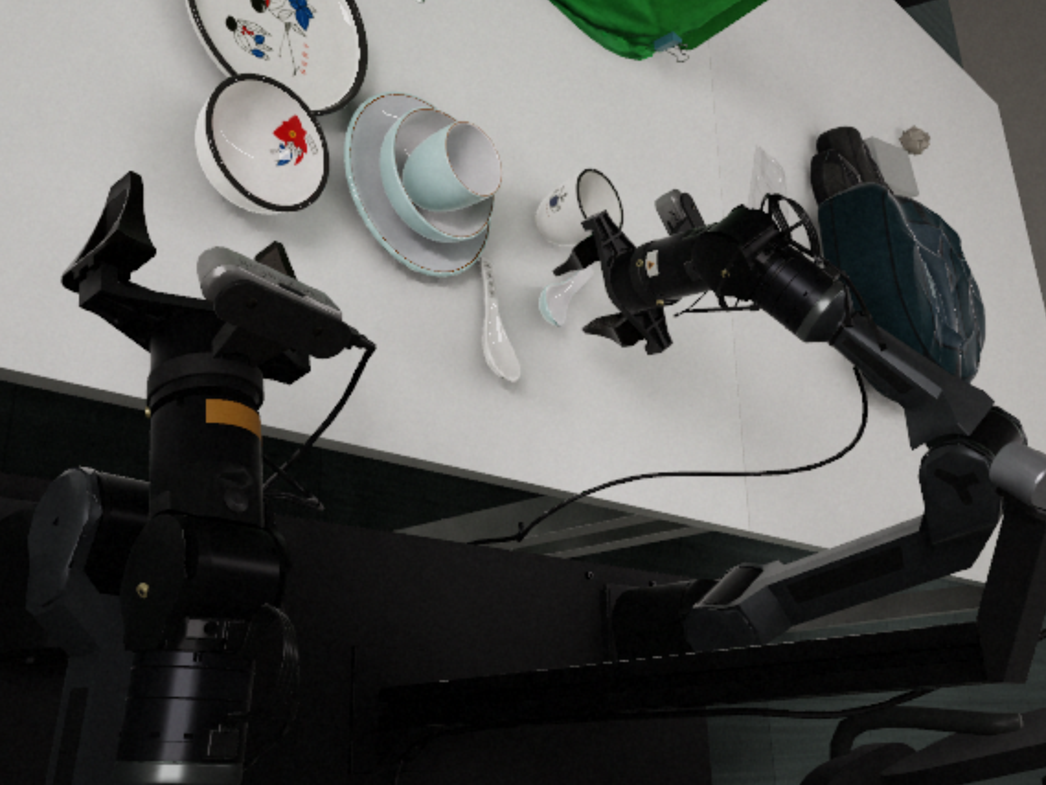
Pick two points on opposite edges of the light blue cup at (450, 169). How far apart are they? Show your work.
True size ≈ 7.1 cm
Edges: (432, 134), (468, 205)
Size in the image = √((468 − 432)² + (205 − 134)²) = 80 px
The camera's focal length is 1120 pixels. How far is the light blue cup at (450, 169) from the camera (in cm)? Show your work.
Distance = focal length × true size ÷ size in the image = 1120 × 7.1 ÷ 80 = 99.4 cm
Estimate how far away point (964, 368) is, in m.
1.733
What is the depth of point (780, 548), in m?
2.846
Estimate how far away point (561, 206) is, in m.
1.148
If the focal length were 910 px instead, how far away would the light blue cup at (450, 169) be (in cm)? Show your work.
Distance = focal length × true size ÷ size in the image = 910 × 7.1 ÷ 80 = 80.8 cm
